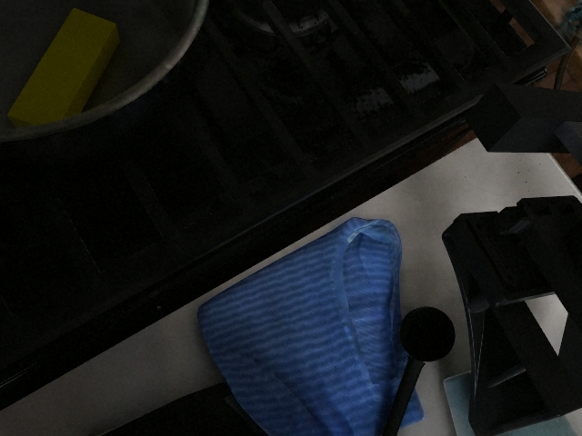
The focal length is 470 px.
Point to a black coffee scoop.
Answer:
[418,335]

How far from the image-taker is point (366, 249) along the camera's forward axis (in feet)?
1.136

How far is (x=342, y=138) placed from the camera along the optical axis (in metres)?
0.375

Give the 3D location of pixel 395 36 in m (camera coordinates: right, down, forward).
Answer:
(0.101, -0.175, 0.453)

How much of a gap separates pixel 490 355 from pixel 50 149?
24.4 cm

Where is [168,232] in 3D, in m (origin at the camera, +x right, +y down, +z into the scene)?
(-0.075, 0.009, 0.287)

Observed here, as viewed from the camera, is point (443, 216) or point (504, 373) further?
point (443, 216)

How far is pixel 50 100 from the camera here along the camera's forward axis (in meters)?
0.270

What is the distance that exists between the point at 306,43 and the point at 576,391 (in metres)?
0.340

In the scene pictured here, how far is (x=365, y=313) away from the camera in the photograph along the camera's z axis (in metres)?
0.330

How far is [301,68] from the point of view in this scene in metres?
0.355

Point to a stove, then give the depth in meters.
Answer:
(358, 153), 0.330 meters

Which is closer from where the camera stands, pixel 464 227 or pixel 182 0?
pixel 464 227

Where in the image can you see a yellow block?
[67, 74]

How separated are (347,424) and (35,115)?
268mm

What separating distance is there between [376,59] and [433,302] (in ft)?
0.619

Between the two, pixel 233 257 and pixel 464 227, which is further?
pixel 233 257

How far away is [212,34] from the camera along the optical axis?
1.113 feet

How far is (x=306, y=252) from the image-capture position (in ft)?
1.106

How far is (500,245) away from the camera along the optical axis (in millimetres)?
245
